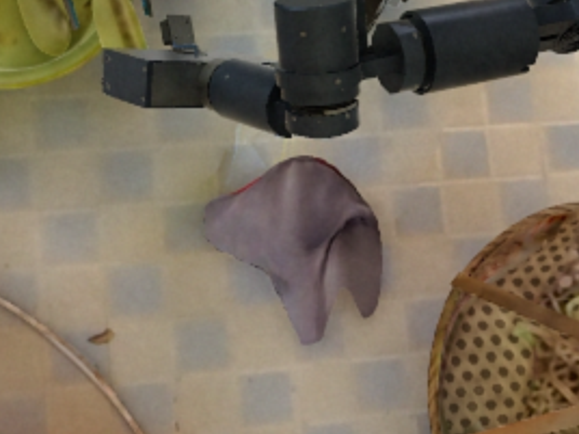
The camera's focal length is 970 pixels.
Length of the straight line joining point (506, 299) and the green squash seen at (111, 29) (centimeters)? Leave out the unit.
50.2
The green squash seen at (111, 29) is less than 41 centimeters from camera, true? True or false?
false
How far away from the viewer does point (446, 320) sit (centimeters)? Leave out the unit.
109.4
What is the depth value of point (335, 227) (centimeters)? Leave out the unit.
122.4
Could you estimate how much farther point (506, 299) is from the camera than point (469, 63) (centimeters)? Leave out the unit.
21.2
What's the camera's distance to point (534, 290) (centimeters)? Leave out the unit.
125.5
